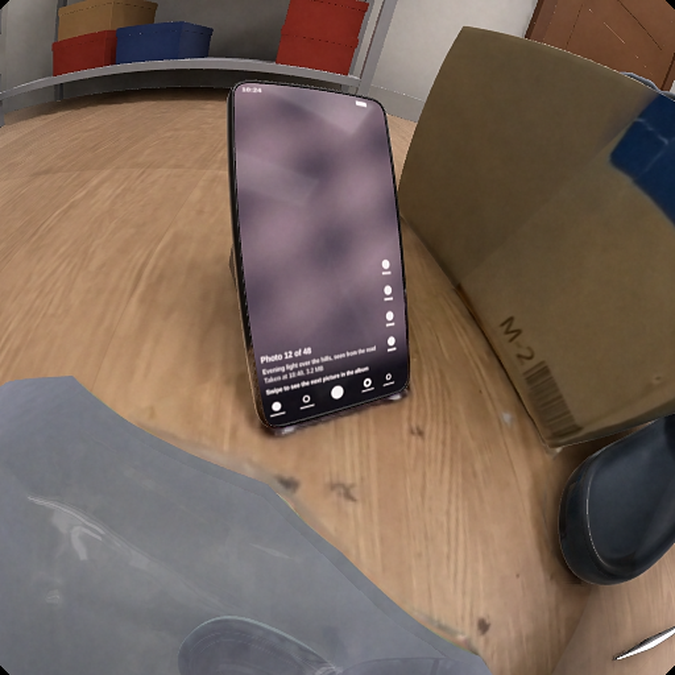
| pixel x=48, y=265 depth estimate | 17 centimeters |
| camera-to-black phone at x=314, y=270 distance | 14 centimeters |
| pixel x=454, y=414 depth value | 18 centimeters |
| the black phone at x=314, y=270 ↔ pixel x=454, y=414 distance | 11 centimeters |
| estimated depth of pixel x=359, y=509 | 13 centimeters |
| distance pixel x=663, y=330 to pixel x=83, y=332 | 31 centimeters |
